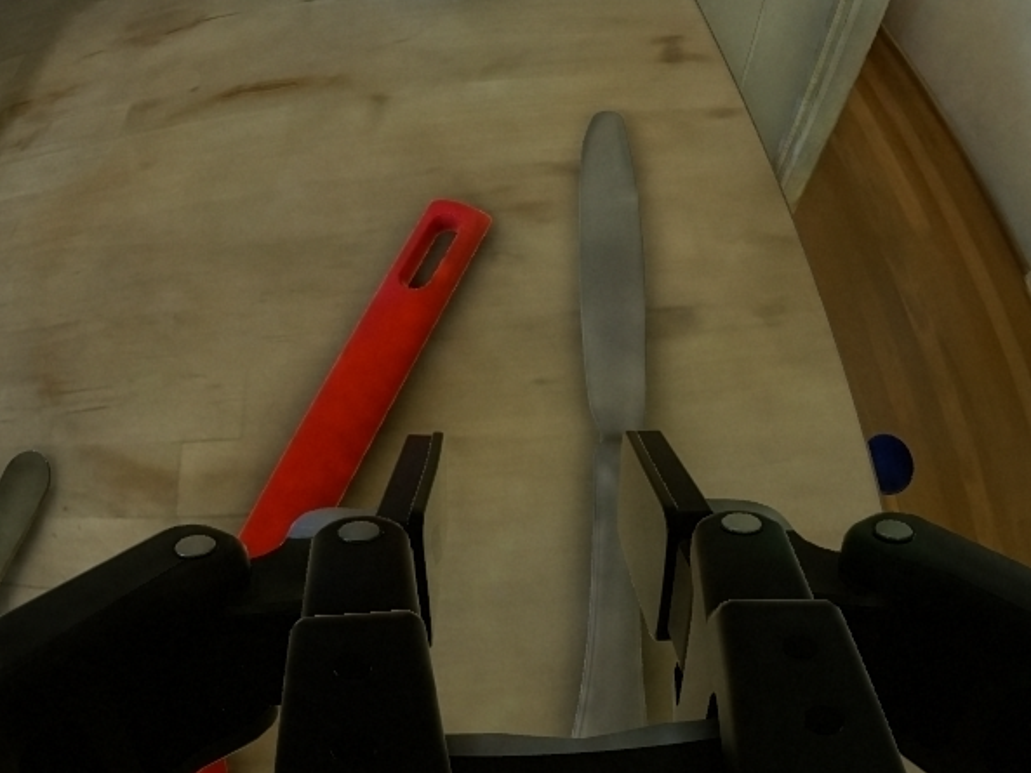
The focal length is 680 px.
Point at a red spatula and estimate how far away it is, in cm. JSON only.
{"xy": [322, 431], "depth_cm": 17.6}
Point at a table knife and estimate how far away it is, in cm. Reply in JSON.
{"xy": [609, 211], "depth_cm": 21.8}
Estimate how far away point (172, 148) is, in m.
0.247
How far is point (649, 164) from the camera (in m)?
0.232
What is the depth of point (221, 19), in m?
0.290
